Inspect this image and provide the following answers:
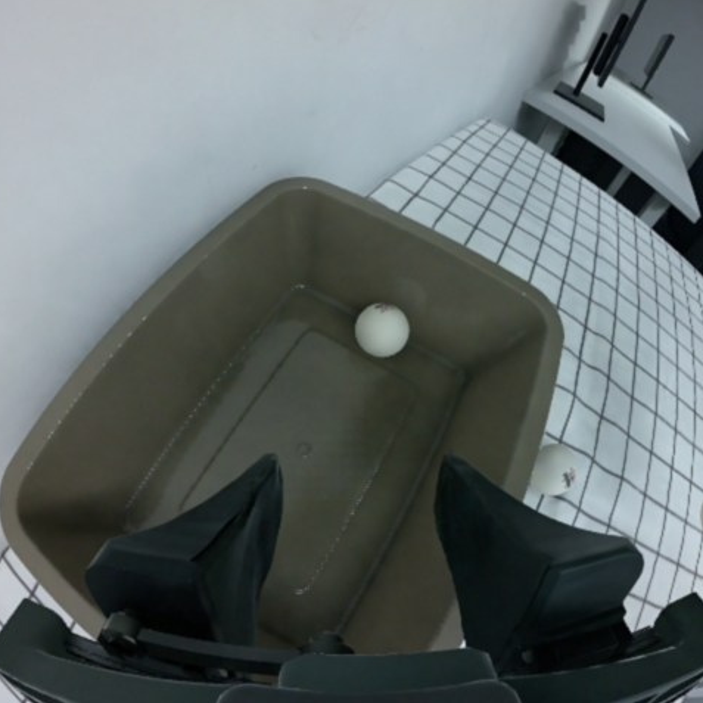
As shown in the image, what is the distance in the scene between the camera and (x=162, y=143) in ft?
0.510

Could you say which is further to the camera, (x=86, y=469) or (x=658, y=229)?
(x=658, y=229)

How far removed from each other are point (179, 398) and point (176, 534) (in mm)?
192

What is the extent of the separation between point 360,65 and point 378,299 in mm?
191

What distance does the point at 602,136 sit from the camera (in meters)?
0.697

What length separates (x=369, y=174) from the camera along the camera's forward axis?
378 mm

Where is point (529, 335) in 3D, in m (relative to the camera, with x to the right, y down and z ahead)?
(0.120, -0.011, 0.236)

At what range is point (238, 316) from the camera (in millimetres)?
263

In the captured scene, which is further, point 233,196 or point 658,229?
point 658,229

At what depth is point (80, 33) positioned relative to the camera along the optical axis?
0.263ft

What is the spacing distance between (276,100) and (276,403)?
205 mm

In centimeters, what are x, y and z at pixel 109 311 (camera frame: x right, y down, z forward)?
(-14.3, -2.3, 19.3)

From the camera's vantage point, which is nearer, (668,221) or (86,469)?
(86,469)

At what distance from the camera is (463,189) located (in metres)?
0.432

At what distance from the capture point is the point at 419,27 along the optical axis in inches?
9.88

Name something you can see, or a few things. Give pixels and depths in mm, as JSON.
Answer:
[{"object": "white table tennis ball", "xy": [373, 324], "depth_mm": 265}, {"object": "monitor", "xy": [604, 56], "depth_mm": 584}]

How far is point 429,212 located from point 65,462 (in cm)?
39.9

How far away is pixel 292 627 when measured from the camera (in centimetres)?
19.3
